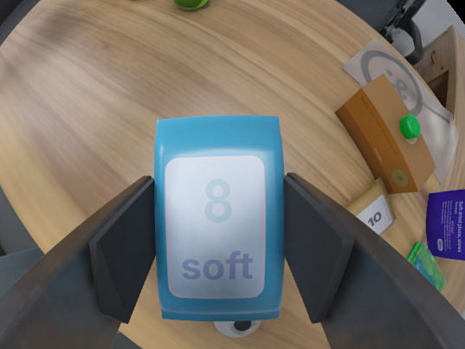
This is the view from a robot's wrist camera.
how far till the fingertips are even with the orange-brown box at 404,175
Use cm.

11.0 cm.

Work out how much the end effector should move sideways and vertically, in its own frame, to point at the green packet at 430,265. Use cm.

37.8 cm right, 14.8 cm down.

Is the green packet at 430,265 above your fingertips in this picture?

No.

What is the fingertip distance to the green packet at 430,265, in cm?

41.5 cm.

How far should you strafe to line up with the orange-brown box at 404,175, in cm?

23.6 cm right.

